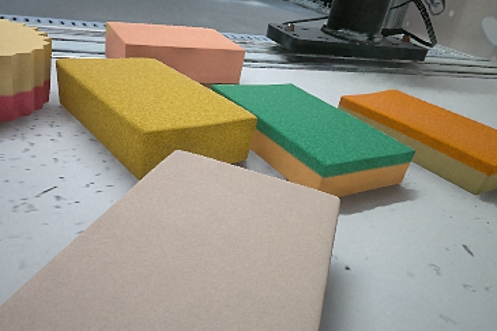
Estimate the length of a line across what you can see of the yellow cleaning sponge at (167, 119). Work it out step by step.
Real span ≈ 10.1 cm
Opposite edges: (77, 119), (257, 119)
Span in pixels = 257 - 77 = 180 px
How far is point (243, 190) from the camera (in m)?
0.156
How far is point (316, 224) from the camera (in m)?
0.144
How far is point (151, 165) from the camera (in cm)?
19.5
